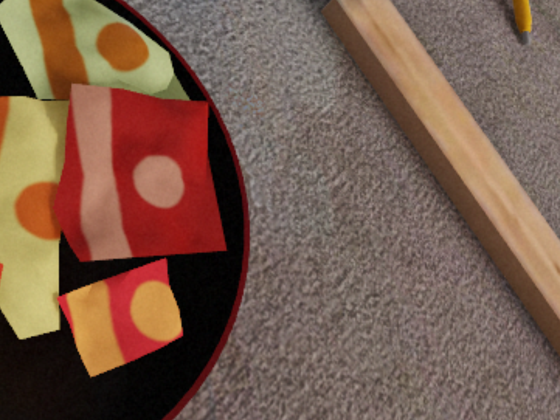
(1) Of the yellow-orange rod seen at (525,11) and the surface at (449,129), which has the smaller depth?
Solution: The surface at (449,129)
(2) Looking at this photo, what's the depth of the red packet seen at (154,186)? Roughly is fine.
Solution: 29 centimeters
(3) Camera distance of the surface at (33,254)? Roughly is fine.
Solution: 25 centimeters
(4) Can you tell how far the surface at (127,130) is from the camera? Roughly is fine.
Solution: 29 centimeters
